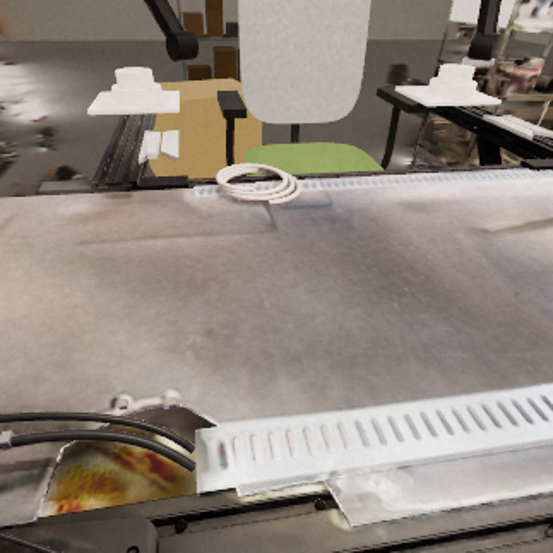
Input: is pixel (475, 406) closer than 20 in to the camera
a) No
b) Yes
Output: b)
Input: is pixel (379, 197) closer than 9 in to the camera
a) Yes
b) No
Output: b)
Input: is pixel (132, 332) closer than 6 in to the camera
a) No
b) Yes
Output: a)
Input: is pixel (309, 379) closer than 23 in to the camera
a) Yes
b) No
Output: a)
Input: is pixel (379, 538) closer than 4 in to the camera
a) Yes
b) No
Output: b)
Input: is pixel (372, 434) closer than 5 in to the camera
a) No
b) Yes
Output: a)
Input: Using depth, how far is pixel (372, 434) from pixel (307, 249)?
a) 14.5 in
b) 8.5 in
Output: b)
